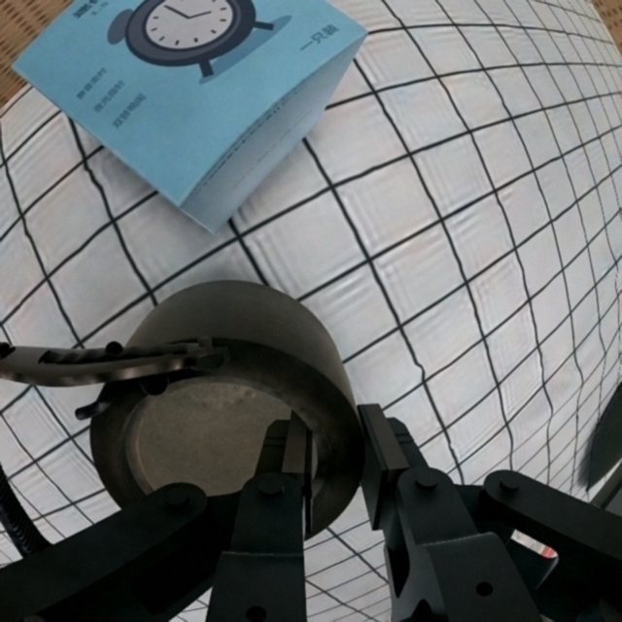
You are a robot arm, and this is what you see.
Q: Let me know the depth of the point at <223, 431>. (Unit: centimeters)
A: It's roughly 12.5 centimeters from the lens.
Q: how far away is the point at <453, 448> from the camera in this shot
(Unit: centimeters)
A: Depth: 17.2 centimeters.
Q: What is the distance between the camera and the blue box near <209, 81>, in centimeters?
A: 5.5 centimeters.
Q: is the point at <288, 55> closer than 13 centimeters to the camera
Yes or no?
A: yes
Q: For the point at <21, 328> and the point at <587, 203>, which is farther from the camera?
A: It's the point at <587, 203>.
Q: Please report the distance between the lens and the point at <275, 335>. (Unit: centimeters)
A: Looks like 7.6 centimeters.
